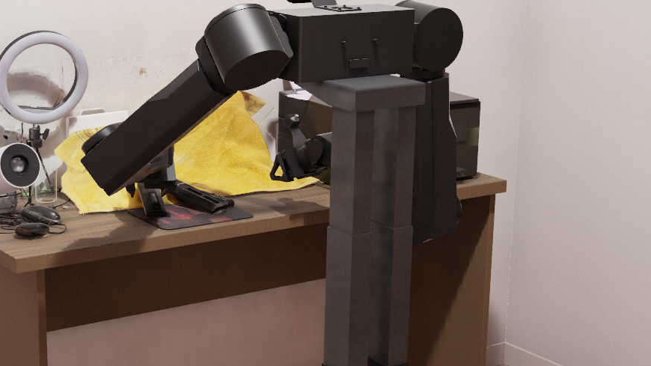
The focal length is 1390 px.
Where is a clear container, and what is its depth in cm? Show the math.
Pixel: (49, 174)
Edge pixels: (45, 202), (46, 159)
Size in the image = √((46 - 45)² + (202 - 159)²) = 43 px
Real size ≈ 10.3 cm
Distance from the camera = focal length × real size / size in the image = 1390 × 10.3 / 43 = 333.0 cm
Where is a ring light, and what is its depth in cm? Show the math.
Pixel: (14, 49)
Edge pixels: (14, 117), (67, 37)
Size in the image = √((67 - 14)² + (117 - 37)²) = 96 px
Real size ≈ 21.6 cm
Distance from the camera = focal length × real size / size in the image = 1390 × 21.6 / 96 = 312.8 cm
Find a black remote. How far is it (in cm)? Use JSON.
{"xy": [208, 206], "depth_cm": 307.3}
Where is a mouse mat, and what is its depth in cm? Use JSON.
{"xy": [191, 216], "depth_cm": 305.4}
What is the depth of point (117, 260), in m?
3.365
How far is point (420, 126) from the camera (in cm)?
265.5
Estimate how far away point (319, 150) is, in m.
2.949
